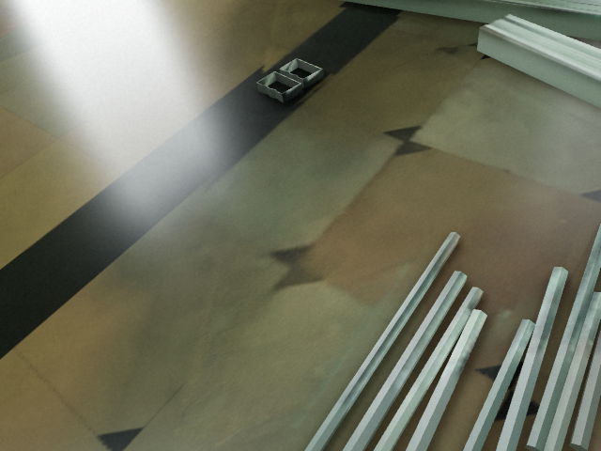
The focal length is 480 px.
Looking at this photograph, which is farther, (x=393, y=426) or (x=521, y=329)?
(x=521, y=329)

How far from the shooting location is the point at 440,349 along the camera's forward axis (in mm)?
540

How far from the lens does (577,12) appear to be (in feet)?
2.900

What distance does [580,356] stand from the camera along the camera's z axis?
51.0cm

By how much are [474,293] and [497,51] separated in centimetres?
53.6

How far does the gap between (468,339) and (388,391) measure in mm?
108

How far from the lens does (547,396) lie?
1.610ft

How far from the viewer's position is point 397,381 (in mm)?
523

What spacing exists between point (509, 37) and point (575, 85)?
0.151 metres

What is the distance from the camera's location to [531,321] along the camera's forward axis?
0.545m

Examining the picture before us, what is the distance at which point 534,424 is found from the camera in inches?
18.80

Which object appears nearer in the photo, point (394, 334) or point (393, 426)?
point (393, 426)

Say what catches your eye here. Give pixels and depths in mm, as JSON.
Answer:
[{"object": "offcut", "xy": [287, 67], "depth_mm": 986}, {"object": "thin pale profile", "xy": [581, 345], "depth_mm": 519}, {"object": "white molding", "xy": [505, 43], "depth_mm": 870}]

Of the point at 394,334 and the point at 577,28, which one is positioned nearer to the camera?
the point at 394,334

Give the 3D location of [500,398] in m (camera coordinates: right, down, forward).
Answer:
(0.206, 0.178, 0.498)

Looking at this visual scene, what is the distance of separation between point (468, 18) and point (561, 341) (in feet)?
2.431

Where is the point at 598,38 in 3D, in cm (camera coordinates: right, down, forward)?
(55.0, -34.4, 89.2)

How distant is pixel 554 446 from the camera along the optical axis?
0.459 metres
